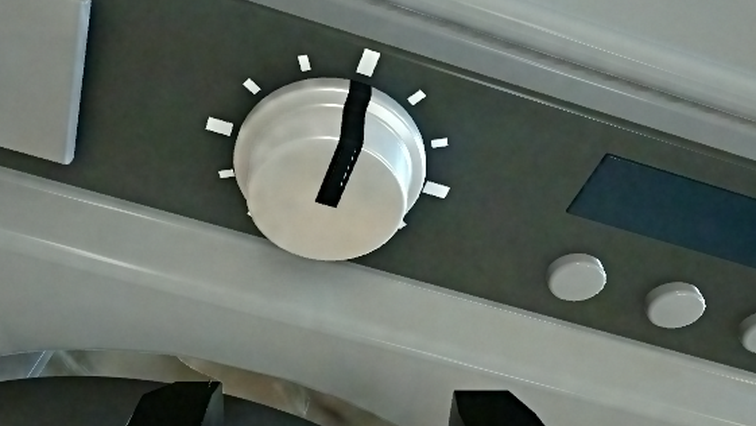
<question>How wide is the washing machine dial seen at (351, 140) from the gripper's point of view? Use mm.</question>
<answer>49</answer>
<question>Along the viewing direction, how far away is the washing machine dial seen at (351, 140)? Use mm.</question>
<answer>145</answer>
